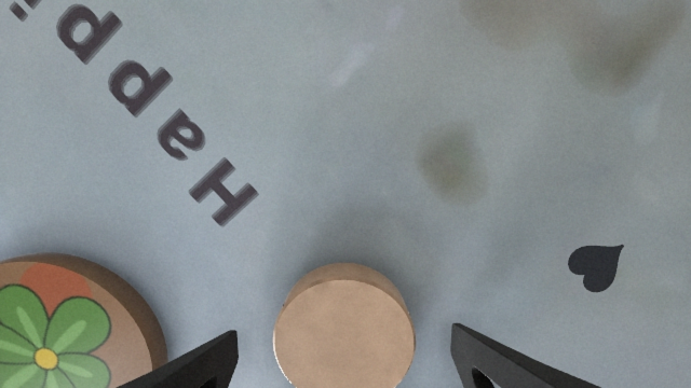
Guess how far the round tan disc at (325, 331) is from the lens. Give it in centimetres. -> about 8.4 centimetres
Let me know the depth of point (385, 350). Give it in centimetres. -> about 8.4 centimetres
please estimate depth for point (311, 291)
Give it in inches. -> about 3.2 inches
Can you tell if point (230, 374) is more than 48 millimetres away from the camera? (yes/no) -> yes
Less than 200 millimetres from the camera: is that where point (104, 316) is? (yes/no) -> yes
